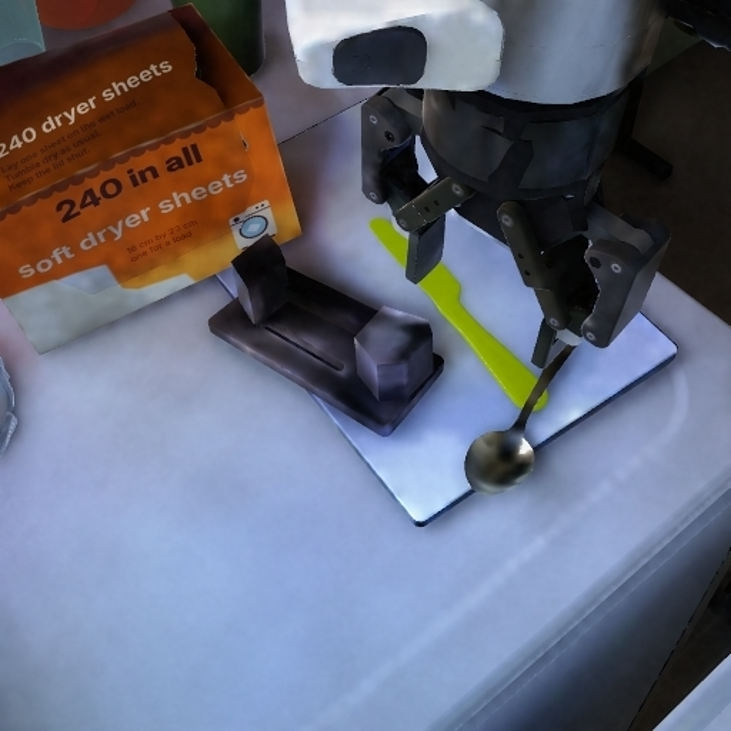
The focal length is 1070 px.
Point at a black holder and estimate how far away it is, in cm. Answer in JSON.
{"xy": [294, 304], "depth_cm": 65.7}
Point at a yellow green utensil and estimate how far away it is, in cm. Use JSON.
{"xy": [451, 307], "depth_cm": 65.5}
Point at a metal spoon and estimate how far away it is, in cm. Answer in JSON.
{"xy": [511, 459], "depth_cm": 59.6}
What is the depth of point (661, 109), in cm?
209.5
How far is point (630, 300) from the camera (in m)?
0.43
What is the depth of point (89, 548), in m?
0.58
